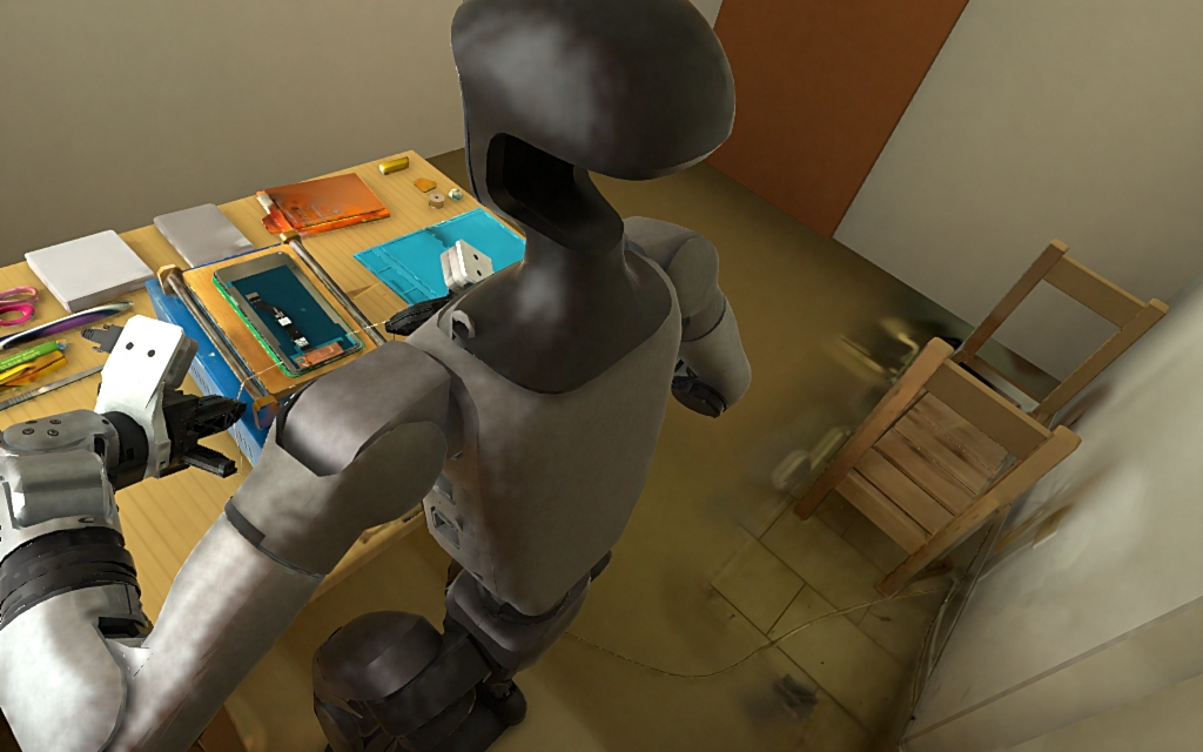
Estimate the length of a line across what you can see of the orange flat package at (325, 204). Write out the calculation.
Actual size ≈ 15.3 cm
Edges: (264, 216), (375, 196)
Size in pixels = √((375 - 264)² + (216 - 196)²) = 113 px
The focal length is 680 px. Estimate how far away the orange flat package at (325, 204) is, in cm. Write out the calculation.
Distance from the camera = focal length × actual size / size in pixels = 680 × 15.3 / 113 = 92.1 cm
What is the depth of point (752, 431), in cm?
193.8
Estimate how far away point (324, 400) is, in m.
0.38
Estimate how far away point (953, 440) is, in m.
1.77
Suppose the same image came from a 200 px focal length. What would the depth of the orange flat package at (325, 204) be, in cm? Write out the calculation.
Distance from the camera = focal length × actual size / size in pixels = 200 × 15.3 / 113 = 27.1 cm
